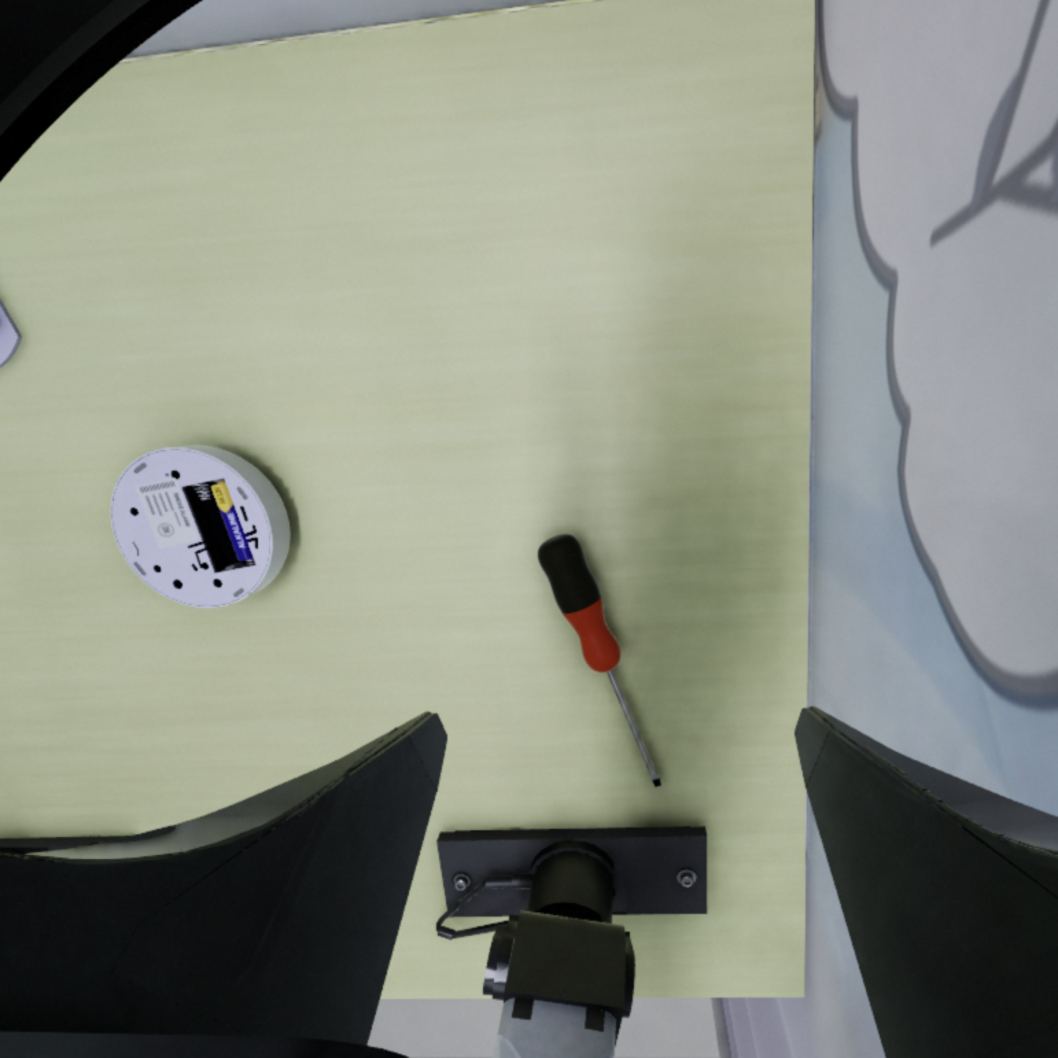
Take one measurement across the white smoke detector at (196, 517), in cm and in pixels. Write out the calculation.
Physical span ≈ 10.1 cm
Edges: (162, 448), (238, 600)
Span in the image = √((238 - 162)² + (600 - 448)²) = 170 px
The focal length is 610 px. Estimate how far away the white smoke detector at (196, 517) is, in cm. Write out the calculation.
Distance = focal length · physical span / span in the image = 610 · 10.1 / 170 = 36.2 cm
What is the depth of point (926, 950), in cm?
9.0
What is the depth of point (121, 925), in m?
0.061
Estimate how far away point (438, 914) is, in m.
0.514
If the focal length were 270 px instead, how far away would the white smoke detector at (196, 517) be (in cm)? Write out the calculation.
Distance = focal length · physical span / span in the image = 270 · 10.1 / 170 = 16.0 cm
